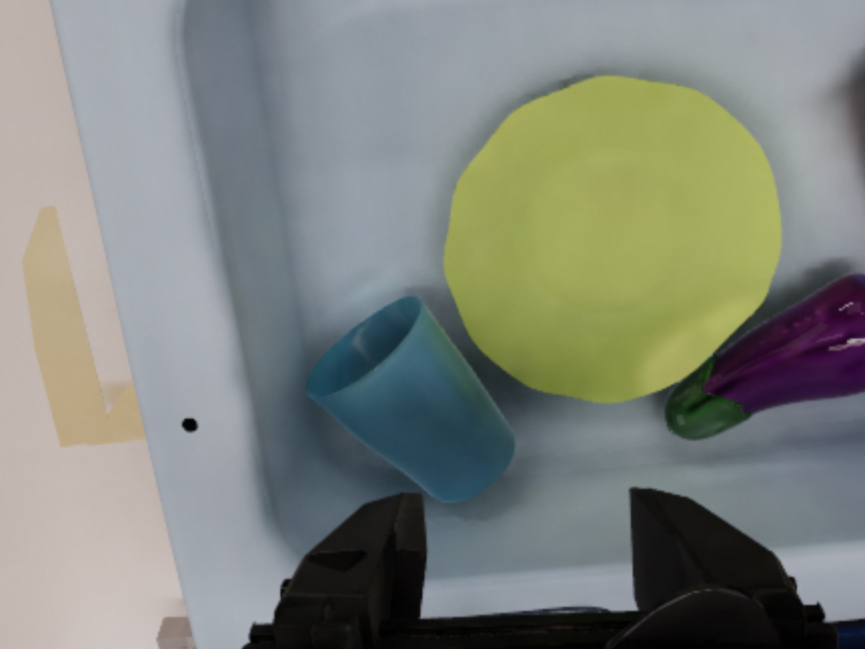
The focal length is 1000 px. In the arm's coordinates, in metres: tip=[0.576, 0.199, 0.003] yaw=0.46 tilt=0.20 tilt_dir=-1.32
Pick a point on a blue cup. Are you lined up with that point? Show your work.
Blue cup: at (441, 427)
Where the gripper would land: (528, 382)
Error right in the image ≈ -0.021 m
Error up in the image ≈ 0.004 m
Image right, in the arm's axes = (cos(yaw), sin(yaw)) = (cos(0.46), sin(0.46)) = (0.896, 0.444)
Image up, in the arm's axes = (-sin(yaw), cos(yaw)) = (-0.444, 0.896)
Move = error right × image right + error up × image up = -0.021 × (0.896, 0.444) + 0.004 × (-0.444, 0.896) = (-0.021, -0.006) m
New position = tip + move = (0.576, 0.199) + (-0.021, -0.006) = (0.555, 0.193) m
Length of the move = √((-0.021)² + (-0.006)²) = 0.022 m
Lined up (within 0.02 m)? 0.022 ≥ 0.02, so no
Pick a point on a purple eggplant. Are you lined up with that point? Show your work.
Purple eggplant: at (769, 363)
Where the gripper would land: (528, 382)
Error right in the image ≈ 0.061 m
Error up in the image ≈ 0.017 m
Image right, in the arm's axes = (cos(yaw), sin(yaw)) = (cos(0.46), sin(0.46)) = (0.896, 0.444)
Image up, in the arm's axes = (-sin(yaw), cos(yaw)) = (-0.444, 0.896)
Move = error right × image right + error up × image up = 0.061 × (0.896, 0.444) + 0.017 × (-0.444, 0.896) = (0.047, 0.042) m
New position = tip + move = (0.576, 0.199) + (0.047, 0.042) = (0.623, 0.241) m
Length of the move = √(0.047² + 0.042²) = 0.063 m
Lined up (within 0.02 m)? 0.063 ≥ 0.02, so no
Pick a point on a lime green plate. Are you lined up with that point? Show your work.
Lime green plate: at (635, 189)
Where the gripper would land: (528, 382)
Error right in the image ≈ 0.026 m
Error up in the image ≈ 0.057 m
Image right, in the arm's axes = (cos(yaw), sin(yaw)) = (cos(0.46), sin(0.46)) = (0.896, 0.444)
Image up, in the arm's axes = (-sin(yaw), cos(yaw)) = (-0.444, 0.896)
Move = error right × image right + error up × image up = 0.026 × (0.896, 0.444) + 0.057 × (-0.444, 0.896) = (-0.002, 0.063) m
New position = tip + move = (0.576, 0.199) + (-0.002, 0.063) = (0.574, 0.262) m
Length of the move = √((-0.002)² + 0.063²) = 0.063 m
Lined up (within 0.02 m)? 0.063 ≥ 0.02, so no
